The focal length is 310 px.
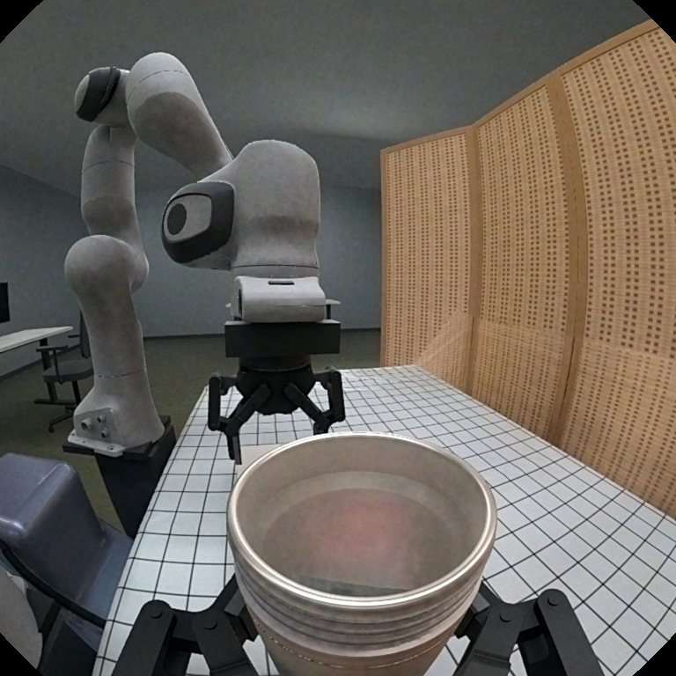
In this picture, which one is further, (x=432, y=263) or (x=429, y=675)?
(x=432, y=263)

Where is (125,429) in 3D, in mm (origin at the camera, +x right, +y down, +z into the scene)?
(-387, 168, 453)

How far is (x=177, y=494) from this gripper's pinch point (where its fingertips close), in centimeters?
38.8

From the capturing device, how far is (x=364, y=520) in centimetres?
9.7

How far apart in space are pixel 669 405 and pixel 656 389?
52 mm

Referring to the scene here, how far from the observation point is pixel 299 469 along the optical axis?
8.8 cm

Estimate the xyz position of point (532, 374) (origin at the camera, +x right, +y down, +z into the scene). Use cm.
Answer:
(62.0, 11.7, 84.9)

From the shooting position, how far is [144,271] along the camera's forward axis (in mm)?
524

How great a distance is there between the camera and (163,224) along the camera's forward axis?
27.1 centimetres

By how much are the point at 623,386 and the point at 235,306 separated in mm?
829

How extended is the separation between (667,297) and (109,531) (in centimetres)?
123.9

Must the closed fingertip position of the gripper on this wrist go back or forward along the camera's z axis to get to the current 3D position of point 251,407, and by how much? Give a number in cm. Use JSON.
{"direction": "forward", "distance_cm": 18.6}

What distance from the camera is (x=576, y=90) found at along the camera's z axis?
472mm

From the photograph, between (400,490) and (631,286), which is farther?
(631,286)

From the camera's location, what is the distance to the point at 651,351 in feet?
1.420

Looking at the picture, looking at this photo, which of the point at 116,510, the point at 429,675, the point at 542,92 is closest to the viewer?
the point at 429,675

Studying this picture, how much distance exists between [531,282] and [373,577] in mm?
986

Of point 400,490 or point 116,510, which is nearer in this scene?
point 400,490

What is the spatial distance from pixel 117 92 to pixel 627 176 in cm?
104.8

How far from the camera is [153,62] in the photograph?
10.26 inches

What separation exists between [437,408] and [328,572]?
0.658 meters

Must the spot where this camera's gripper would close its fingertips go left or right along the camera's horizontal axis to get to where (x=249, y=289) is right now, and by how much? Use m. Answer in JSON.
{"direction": "left", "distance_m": 0.073}

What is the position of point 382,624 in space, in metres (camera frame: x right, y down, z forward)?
(0.008, 0.048, 0.036)

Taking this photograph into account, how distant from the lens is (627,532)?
220 mm

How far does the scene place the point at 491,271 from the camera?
3.407 ft

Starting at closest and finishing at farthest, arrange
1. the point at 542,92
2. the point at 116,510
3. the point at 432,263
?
1. the point at 116,510
2. the point at 542,92
3. the point at 432,263

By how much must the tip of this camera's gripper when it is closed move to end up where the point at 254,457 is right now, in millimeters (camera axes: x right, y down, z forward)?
(-125, 80, 302)
